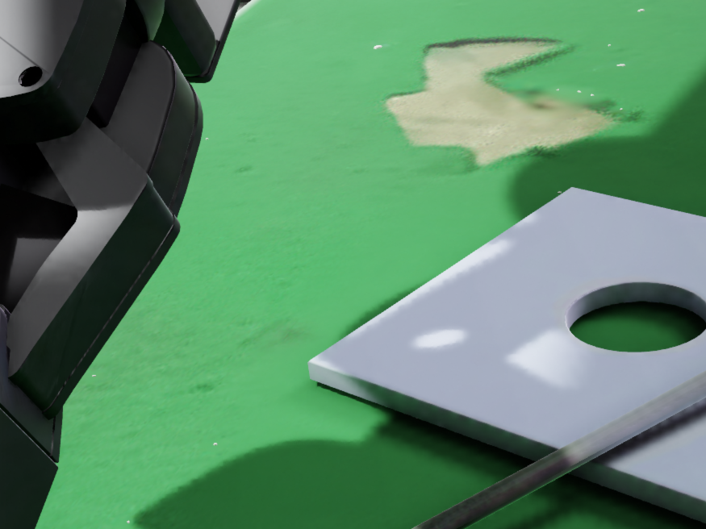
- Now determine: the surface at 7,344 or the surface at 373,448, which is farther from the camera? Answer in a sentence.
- The farther one is the surface at 373,448.
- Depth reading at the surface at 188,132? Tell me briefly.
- Looks like 31.8 centimetres.
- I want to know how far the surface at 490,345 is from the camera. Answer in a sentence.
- Its depth is about 38.9 centimetres.
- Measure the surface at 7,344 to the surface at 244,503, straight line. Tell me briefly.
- Approximately 10.5 centimetres.
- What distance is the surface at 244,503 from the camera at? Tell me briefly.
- Somewhere near 35.4 centimetres.
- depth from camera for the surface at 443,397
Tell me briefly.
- 37.0 centimetres from the camera.
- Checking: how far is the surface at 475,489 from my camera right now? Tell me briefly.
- Depth: 34.8 centimetres.
